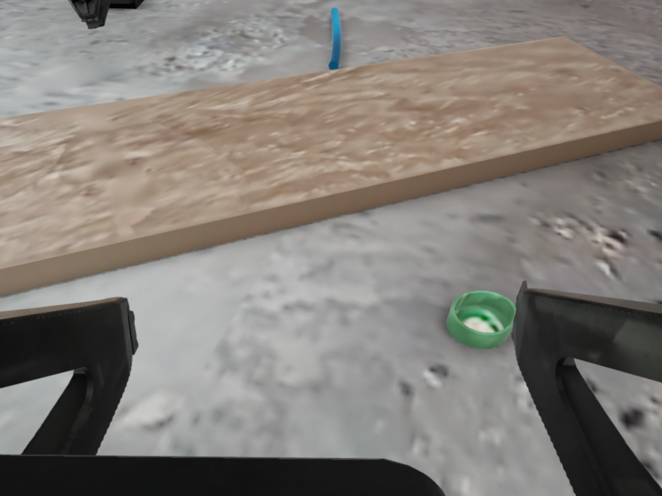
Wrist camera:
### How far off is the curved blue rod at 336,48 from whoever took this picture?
About 0.467 meters.

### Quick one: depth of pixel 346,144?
I'd say 0.322 meters.

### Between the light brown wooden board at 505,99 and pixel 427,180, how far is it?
Straight line: 0.129 meters.

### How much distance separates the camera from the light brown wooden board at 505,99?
I'd estimate 0.376 meters.

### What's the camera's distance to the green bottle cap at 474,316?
It's about 0.242 meters away.

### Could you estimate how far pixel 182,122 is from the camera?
Around 0.338 meters.

